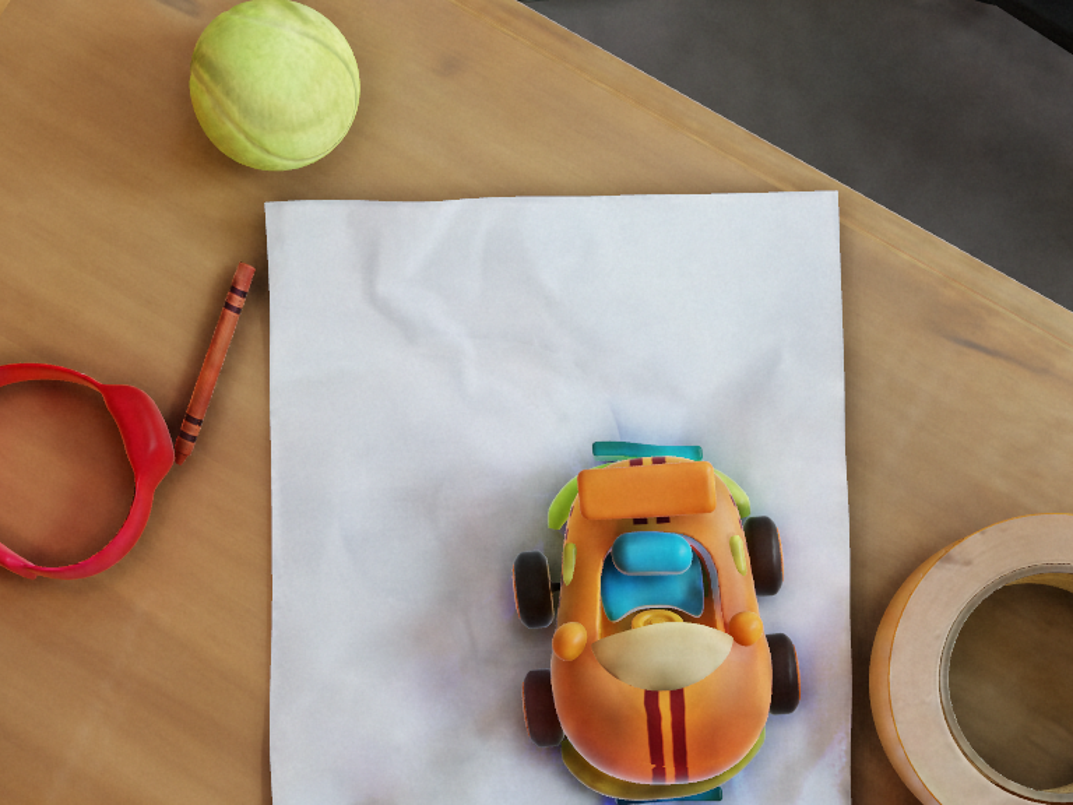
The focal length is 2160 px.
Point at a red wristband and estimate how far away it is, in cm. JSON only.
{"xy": [133, 401], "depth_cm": 78.7}
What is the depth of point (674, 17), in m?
1.584
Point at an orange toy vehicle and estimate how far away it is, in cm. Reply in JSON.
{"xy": [644, 573], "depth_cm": 75.2}
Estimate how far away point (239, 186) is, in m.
0.825
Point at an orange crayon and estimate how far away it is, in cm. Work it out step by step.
Pixel: (204, 379)
Edge pixels: (178, 463), (247, 264)
Apparent size = √((247 - 178)² + (463 - 264)²) = 211 px
Actual size ≈ 7.9 cm
Distance from the camera = focal length × actual size / apparent size = 2160 × 7.9 / 211 = 80.9 cm
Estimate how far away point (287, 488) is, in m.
0.806
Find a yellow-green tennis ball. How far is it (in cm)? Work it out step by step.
Pixel: (303, 101)
Edge pixels: (190, 85), (360, 85)
Apparent size = 360 - 190 = 170 px
Actual size ≈ 6.2 cm
Distance from the camera = focal length × actual size / apparent size = 2160 × 6.2 / 170 = 78.8 cm
